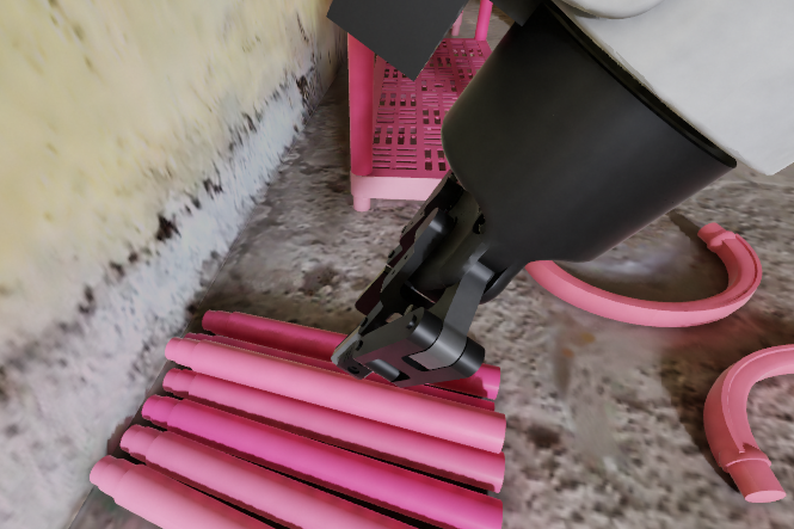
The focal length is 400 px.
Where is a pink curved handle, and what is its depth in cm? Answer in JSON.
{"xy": [748, 461], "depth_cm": 24.9}
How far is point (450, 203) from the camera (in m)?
0.17
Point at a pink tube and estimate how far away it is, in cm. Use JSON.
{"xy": [337, 428], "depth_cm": 26.9}
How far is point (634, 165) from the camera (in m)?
0.10
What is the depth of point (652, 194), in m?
0.11
